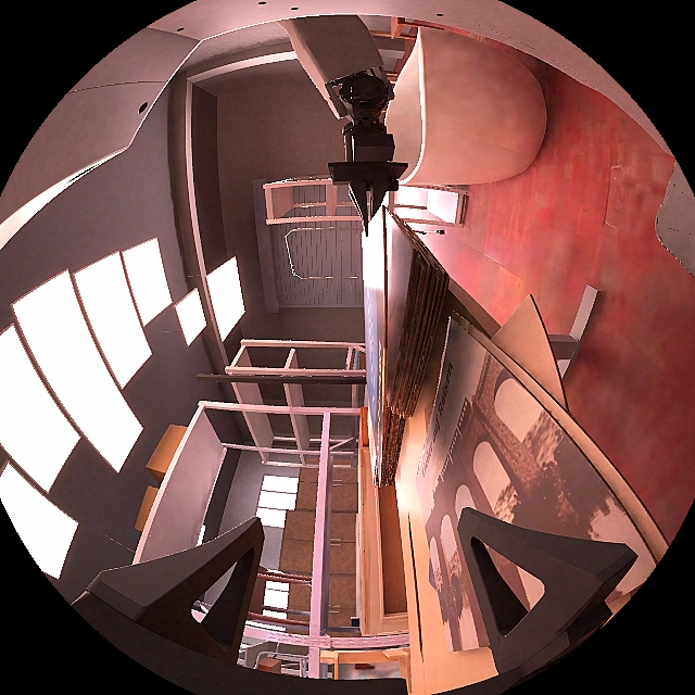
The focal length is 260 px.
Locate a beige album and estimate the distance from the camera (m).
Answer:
(585, 438), 0.093 m

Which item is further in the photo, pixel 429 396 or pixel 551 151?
pixel 551 151

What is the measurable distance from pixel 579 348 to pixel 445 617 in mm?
973

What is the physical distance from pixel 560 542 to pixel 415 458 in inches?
18.83

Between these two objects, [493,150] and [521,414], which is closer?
[521,414]

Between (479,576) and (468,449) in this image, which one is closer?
(479,576)

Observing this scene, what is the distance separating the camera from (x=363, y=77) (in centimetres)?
21.9

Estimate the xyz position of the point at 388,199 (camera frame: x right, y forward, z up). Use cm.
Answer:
(28.9, 163.2, 105.1)

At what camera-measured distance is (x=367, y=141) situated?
0.207m

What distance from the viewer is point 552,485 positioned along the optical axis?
10.8 centimetres

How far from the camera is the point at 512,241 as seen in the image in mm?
1144

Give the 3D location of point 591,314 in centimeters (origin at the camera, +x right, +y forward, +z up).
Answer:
(86.1, 63.1, 11.7)

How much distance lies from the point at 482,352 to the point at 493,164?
114.8cm

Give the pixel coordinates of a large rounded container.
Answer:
(484, 131)

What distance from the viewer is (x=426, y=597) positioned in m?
0.286

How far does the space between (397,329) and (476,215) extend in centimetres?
163.5

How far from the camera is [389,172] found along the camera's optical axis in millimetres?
299

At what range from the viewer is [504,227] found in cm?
119.5

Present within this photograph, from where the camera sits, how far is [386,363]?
0.233 meters
